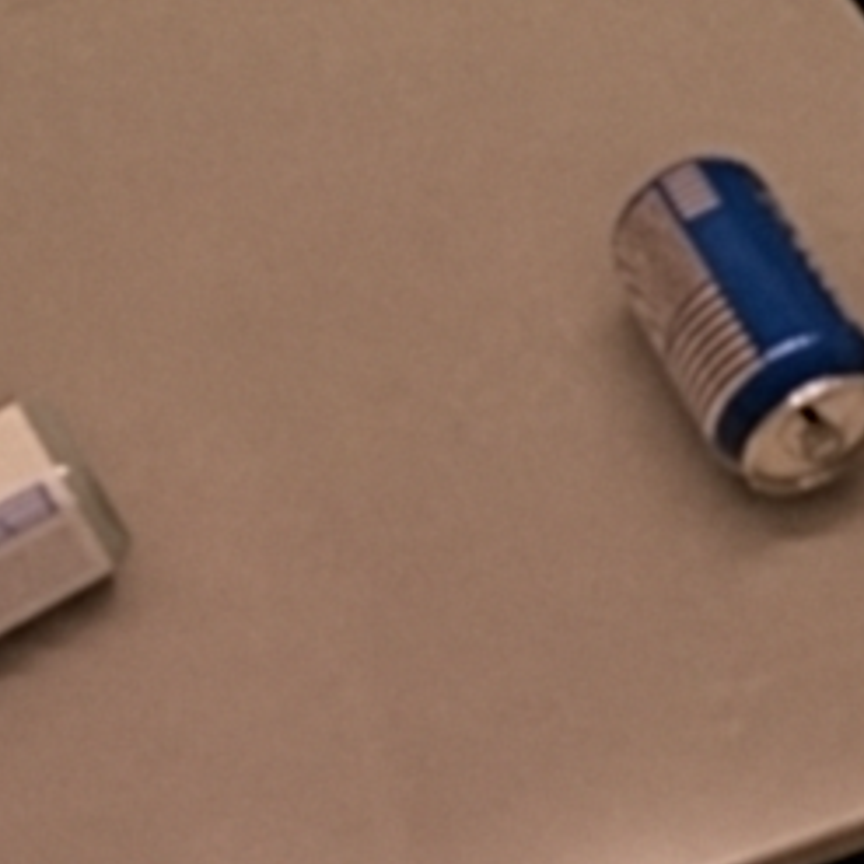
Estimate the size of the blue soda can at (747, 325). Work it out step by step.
Actual span ≈ 12.9 cm
Endpoints: (647, 175), (844, 471)
Span in the image = √((844 − 647)² + (471 − 175)²) = 356 px
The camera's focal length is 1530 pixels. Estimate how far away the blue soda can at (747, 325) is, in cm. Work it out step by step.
Distance = focal length × actual span ÷ span in the image = 1530 × 12.9 ÷ 356 = 55.4 cm
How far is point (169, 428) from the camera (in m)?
0.607
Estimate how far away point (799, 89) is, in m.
0.663
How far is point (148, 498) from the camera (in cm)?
59.0
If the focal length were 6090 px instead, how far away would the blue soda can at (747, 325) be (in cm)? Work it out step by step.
Distance = focal length × actual span ÷ span in the image = 6090 × 12.9 ÷ 356 = 220.7 cm
